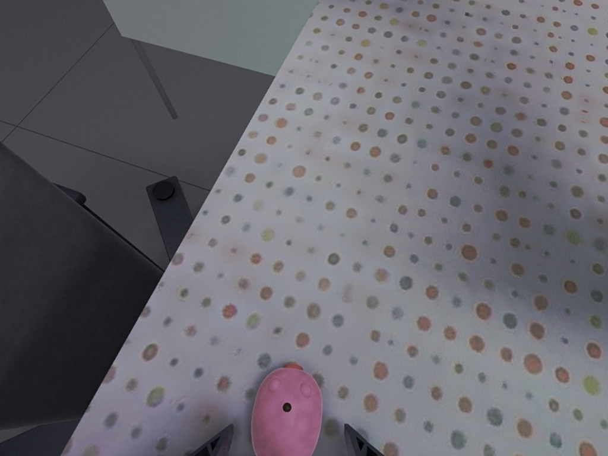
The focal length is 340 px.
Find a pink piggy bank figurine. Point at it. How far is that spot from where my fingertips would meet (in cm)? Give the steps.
Where the fingertips would meet: pixel (288, 428), depth ≈ 14.4 cm
Pink piggy bank figurine: pixel (279, 408), depth ≈ 14.6 cm
Ahead = object depth - fingertip depth = 14.6 - 14.4 = 0.2 cm
Right of the fingertips ≈ -0.4 cm
Down from the fingertips ≈ -0.8 cm
Distance = √(ahead² + right² + down²) = √(0.2² + (-0.4)² + (-0.8)²) = 0.9 cm
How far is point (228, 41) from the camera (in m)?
0.70
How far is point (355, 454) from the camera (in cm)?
12.2
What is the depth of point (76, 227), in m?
0.18
